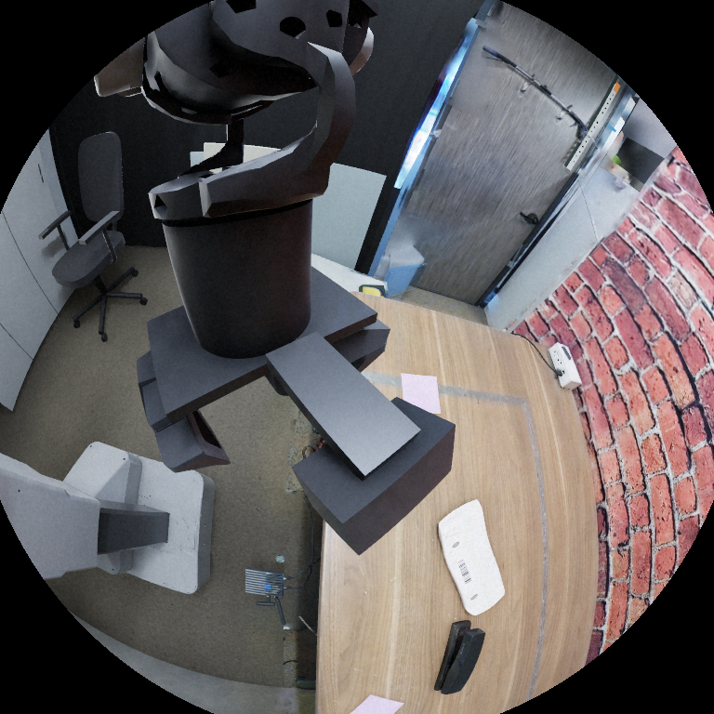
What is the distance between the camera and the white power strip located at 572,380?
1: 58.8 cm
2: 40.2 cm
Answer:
1
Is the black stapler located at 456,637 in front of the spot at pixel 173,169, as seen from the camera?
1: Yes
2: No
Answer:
1
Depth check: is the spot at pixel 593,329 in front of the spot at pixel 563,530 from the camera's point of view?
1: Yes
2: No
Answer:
2
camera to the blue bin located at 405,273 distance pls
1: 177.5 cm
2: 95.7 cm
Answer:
1
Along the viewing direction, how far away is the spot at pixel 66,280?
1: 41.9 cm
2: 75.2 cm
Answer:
2
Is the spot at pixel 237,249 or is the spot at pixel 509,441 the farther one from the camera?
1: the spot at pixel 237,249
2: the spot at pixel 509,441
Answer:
2
